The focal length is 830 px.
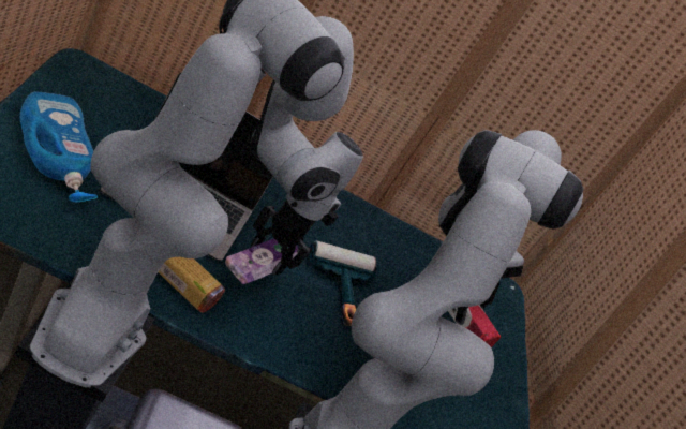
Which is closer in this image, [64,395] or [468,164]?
[468,164]

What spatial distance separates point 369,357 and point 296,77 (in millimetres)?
841

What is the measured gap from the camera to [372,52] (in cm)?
230.1

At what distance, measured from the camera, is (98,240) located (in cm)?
169.7

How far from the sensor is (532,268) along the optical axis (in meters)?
2.541

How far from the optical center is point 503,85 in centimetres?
228.8

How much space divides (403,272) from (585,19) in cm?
80.4

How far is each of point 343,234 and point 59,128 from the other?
73.0 centimetres

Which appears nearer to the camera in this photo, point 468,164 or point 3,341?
point 468,164

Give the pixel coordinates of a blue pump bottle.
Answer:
(49, 112)

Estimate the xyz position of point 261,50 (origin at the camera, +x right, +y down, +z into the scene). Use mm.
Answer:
(-119, -238, 1209)

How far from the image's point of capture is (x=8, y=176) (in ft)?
5.586

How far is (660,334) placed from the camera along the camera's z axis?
77.66 inches

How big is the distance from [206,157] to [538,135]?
1.968ft

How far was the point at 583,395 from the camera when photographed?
2122 millimetres

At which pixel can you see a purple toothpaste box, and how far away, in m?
(248, 270), 1.717 m

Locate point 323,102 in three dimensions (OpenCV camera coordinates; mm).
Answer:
(-32, -183, 1358)

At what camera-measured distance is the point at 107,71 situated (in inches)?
83.24

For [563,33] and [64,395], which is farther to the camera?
[563,33]
